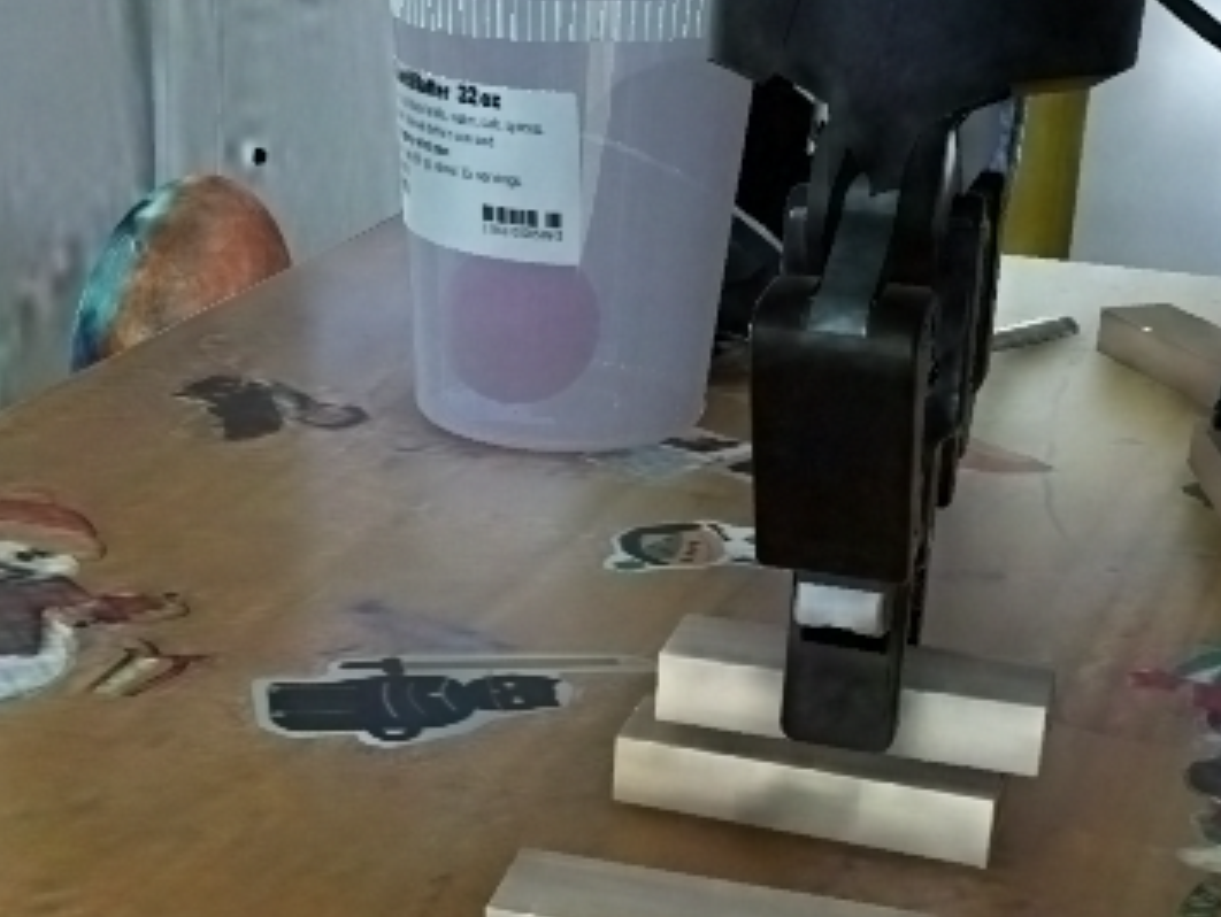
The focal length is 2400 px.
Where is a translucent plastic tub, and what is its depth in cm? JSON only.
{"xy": [522, 108], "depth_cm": 65.1}
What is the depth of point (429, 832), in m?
0.481
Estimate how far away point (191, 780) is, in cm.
50.2
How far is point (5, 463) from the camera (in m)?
0.692
